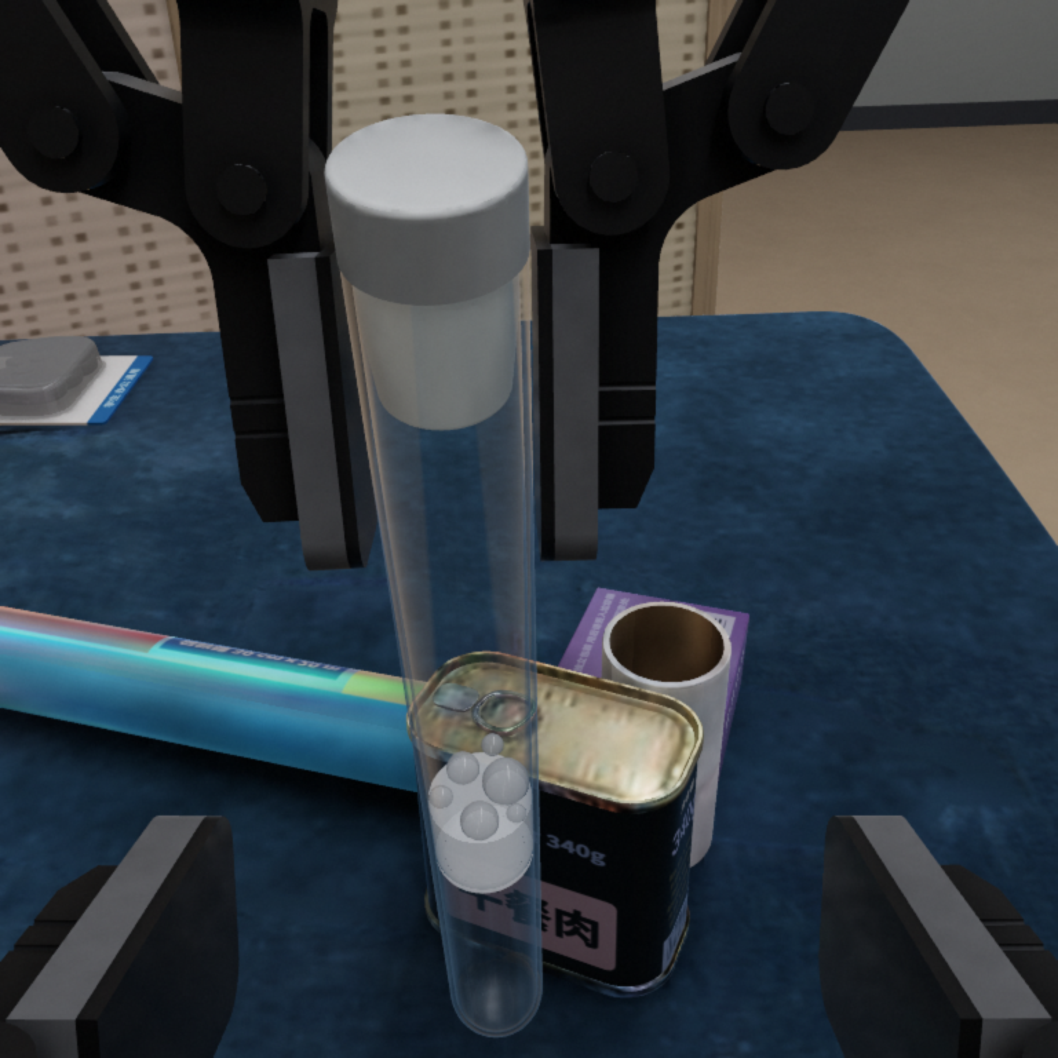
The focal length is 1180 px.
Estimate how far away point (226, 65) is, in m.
0.118
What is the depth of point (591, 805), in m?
0.360
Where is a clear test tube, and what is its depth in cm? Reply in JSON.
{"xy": [451, 533], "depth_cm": 14.5}
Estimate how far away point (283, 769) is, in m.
0.503
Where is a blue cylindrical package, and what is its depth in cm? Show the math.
Location: (163, 677)
Endpoints: (198, 747), (219, 644)
Size in the image = sqrt((219 - 198)**2 + (747 - 644)**2) = 105 px
True size ~ 4.4 cm
Distance = focal length * true size / size in the image = 1180 * 4.4 / 105 = 49.4 cm
